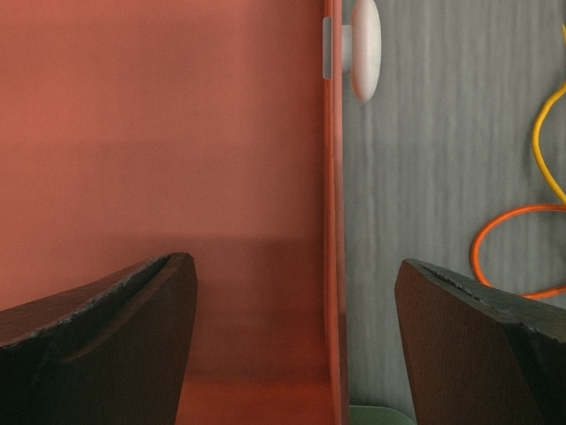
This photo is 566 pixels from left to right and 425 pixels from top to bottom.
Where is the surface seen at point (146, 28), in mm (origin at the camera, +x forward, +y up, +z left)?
(158, 53, 39)

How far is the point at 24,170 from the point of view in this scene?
6.47 inches

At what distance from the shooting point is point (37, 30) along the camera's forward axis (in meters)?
0.16

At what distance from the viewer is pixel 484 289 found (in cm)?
8.4

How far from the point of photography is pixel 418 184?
0.528 feet

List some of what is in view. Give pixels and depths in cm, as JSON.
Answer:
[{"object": "orange cable", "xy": [474, 247], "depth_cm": 15.8}]

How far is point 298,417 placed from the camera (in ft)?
0.45

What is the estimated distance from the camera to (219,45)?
158mm

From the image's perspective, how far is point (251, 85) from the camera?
0.16 meters

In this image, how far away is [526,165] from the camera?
0.513ft

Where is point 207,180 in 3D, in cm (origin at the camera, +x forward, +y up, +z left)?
(16.2, 0.9, 2.2)

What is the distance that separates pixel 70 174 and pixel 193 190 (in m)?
0.04

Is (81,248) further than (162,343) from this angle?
Yes

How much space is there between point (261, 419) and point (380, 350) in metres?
0.05

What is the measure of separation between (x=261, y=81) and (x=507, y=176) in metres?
0.08

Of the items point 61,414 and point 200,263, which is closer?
point 61,414

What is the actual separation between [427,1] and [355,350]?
0.346 ft
